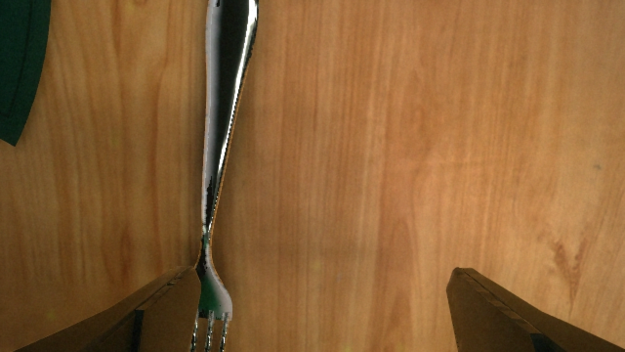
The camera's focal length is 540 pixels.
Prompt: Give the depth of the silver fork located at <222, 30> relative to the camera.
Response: 0.178 m.

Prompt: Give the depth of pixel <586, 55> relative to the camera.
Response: 0.182 m.

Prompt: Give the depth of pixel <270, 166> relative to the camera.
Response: 0.191 m.

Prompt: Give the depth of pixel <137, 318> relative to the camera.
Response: 0.107 m.

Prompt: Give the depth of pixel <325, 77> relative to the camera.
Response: 0.185 m.

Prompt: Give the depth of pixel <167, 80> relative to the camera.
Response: 0.185 m.

